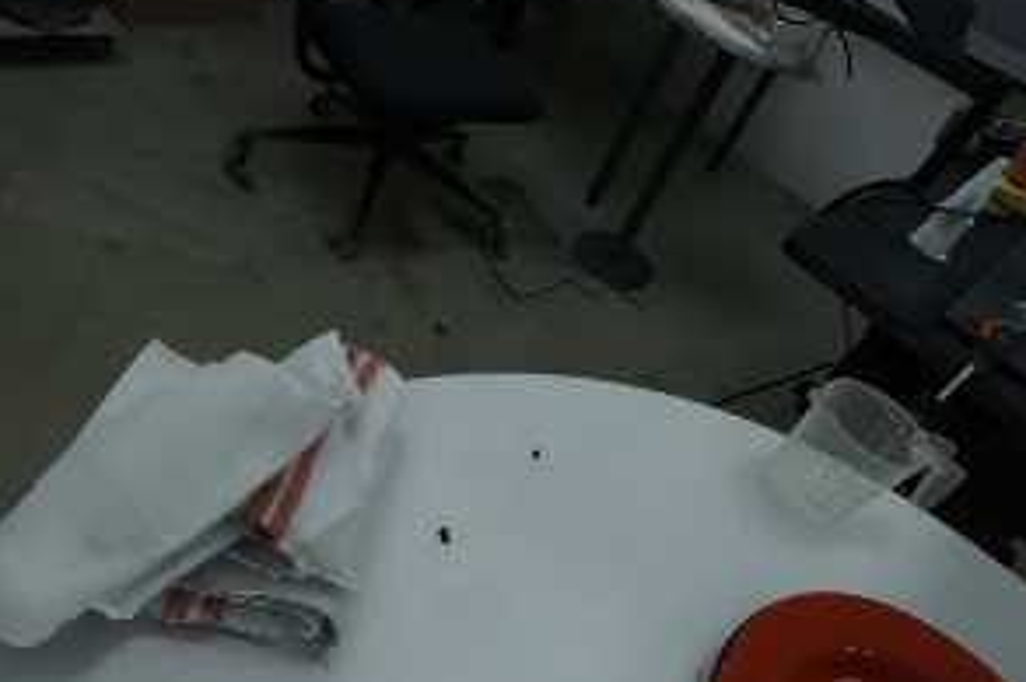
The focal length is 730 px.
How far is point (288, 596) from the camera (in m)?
0.338
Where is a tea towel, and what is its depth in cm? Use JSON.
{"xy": [201, 480], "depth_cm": 30.8}
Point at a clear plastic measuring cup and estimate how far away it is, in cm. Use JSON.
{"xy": [856, 435], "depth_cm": 57.1}
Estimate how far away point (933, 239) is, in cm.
79.7
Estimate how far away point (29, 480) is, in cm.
111.9
